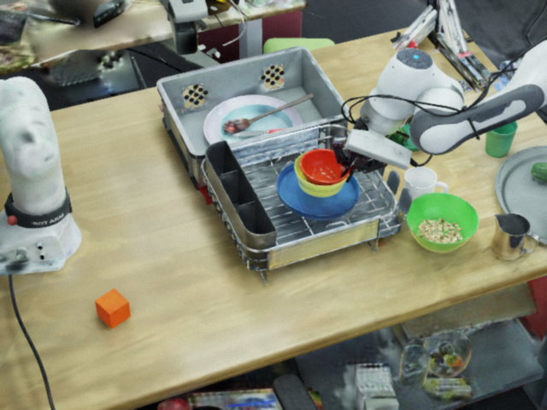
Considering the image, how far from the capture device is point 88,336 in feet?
7.14

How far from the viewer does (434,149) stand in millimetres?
2027

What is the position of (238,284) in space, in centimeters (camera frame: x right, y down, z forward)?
(-7.6, 17.0, 227.6)

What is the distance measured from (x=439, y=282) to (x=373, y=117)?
411 millimetres

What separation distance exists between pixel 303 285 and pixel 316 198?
201 mm

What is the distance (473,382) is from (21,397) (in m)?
1.29

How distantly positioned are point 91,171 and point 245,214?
47.6cm

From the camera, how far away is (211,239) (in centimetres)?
236.7

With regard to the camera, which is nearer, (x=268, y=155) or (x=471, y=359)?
(x=268, y=155)

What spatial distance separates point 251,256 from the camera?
7.277 feet

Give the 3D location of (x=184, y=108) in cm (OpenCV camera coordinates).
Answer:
(-22.4, -24.3, 264.1)

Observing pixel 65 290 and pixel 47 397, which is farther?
pixel 65 290

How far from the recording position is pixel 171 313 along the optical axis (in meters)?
2.22

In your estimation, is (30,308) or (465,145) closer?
(30,308)

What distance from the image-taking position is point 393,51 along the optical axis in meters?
2.85

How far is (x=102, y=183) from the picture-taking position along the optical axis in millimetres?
2493

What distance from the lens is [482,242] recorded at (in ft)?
7.76

